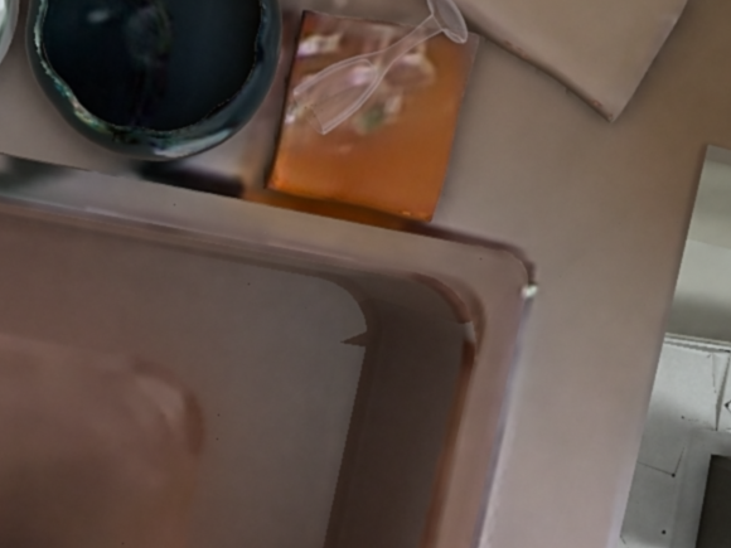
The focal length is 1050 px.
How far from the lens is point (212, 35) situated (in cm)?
50.6

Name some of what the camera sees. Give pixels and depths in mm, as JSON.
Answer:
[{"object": "dark teal bowl", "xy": [164, 4], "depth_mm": 501}, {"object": "little goblet", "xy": [329, 105], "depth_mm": 490}]

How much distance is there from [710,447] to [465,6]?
0.813 m

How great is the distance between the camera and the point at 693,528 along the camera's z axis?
1188 millimetres

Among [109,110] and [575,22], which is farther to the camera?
[575,22]

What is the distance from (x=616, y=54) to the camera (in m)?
0.546

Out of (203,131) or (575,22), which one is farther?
(575,22)

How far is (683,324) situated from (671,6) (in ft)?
3.176

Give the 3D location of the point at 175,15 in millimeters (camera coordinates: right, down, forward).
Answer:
(-91, -123, 502)

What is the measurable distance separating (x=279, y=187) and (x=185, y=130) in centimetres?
6.2

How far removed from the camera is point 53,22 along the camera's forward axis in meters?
0.489

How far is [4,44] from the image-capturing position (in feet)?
1.545

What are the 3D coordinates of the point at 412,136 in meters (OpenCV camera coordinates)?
(0.023, -0.068, 0.525)

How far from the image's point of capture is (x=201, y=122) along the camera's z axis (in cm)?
46.7

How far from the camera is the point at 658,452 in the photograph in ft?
3.846

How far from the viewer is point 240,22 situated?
0.509 m

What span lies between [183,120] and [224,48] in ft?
0.132
